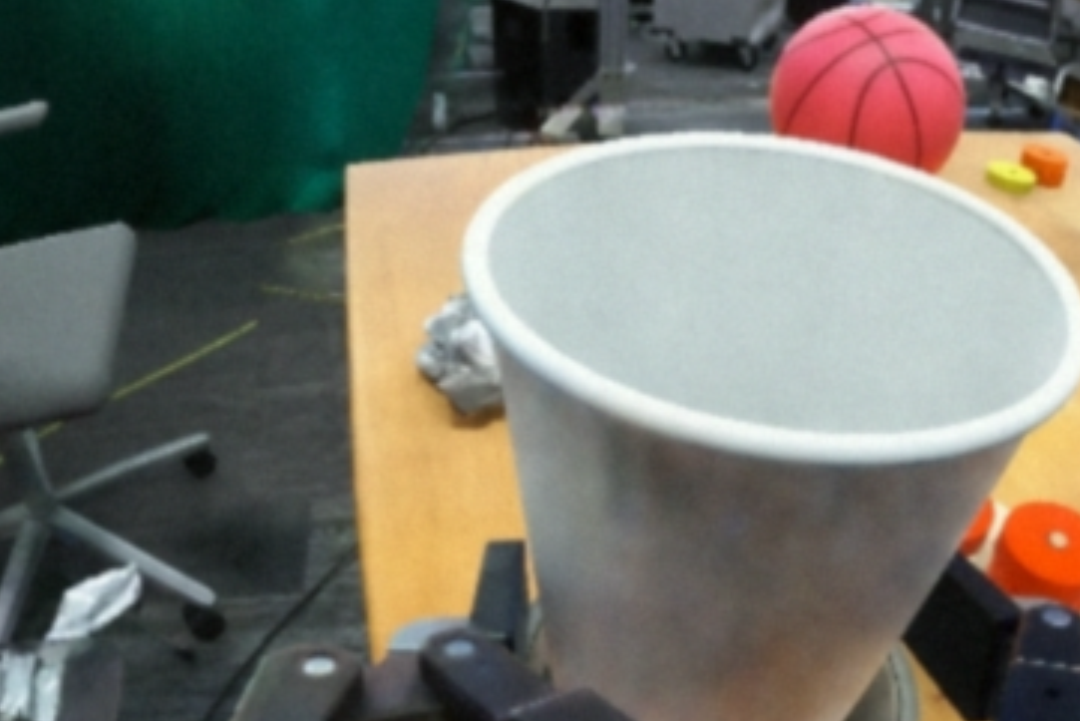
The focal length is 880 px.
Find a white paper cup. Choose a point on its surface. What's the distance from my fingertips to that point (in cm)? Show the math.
Where the fingertips would meet: pixel (711, 562), depth ≈ 16.9 cm
White paper cup: pixel (773, 390), depth ≈ 17.6 cm
Forward = object depth − fingertip depth = 17.6 − 16.9 = 0.7 cm
Right of the fingertips ≈ 1.3 cm
Down from the fingertips ≈ -3.4 cm
Total distance = √(forward² + right² + down²) = √(0.7² + 1.3² + (-3.4)²) = 3.7 cm
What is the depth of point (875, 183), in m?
0.150
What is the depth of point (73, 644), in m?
0.378
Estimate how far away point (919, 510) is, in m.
0.095
